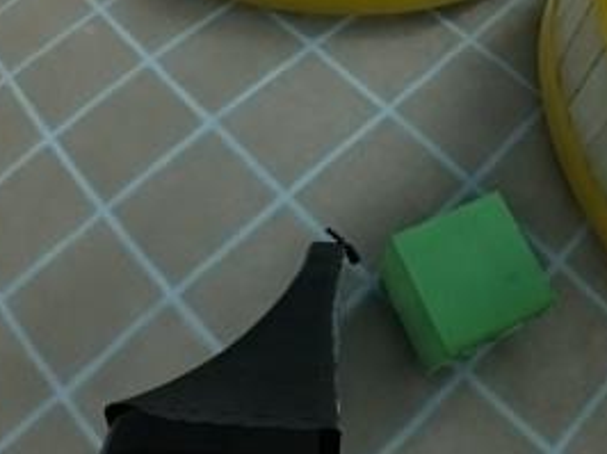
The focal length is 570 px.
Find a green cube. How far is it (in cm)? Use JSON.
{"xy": [462, 272], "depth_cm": 14.0}
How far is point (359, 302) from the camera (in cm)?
17.0
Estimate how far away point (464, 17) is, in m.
0.218
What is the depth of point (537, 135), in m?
0.195
